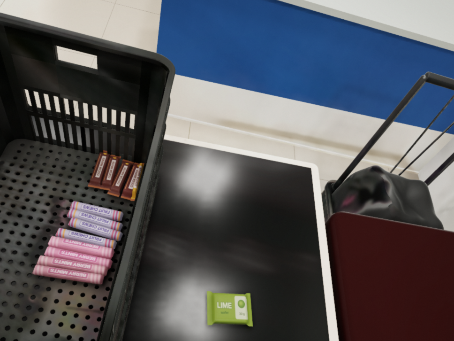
From this photo, how wide is the green wafer pack at (x=216, y=312)? Report lengths in metres. Answer in JSON. -> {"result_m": 0.063}
Actual length of the green wafer pack at (x=216, y=312), please. Report lengths in metres. Answer in JSON. -> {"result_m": 0.094}
Given the green wafer pack at (x=216, y=312) and the chocolate bar at (x=112, y=163), return the one farther from the camera. Answer in JSON. -> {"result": "chocolate bar"}
